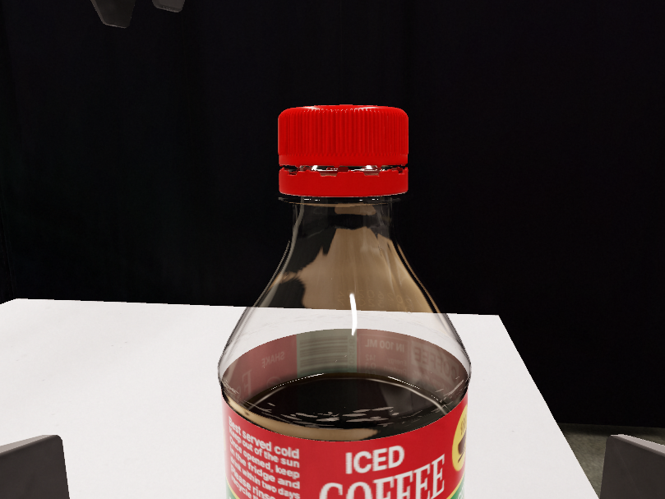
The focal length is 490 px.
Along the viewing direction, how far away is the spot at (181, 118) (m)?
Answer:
~1.22 m
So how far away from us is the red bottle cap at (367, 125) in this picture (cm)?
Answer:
~10 cm
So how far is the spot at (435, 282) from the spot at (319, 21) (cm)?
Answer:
~76 cm
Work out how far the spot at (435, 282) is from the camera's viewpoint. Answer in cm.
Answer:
~141 cm
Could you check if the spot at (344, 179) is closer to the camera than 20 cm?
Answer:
Yes
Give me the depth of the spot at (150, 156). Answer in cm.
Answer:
~128 cm
